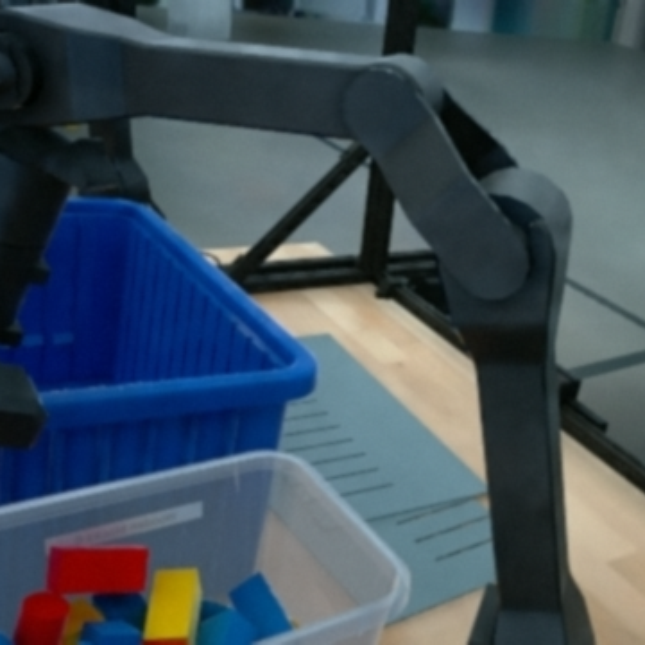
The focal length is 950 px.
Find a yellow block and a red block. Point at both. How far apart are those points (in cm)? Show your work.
Yellow block: pixel (181, 606), depth ≈ 62.0 cm
Red block: pixel (129, 568), depth ≈ 61.4 cm
Difference across the image ≈ 4.1 cm
Depth difference = 62.0 − 61.4 = 0.6 cm
Straight-line distance = √(difference across the image² + depth difference²) = √(4.1² + 0.6²) = 4.1 cm
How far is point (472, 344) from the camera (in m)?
0.460
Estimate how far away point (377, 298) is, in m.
1.403
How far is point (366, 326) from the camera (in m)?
1.304
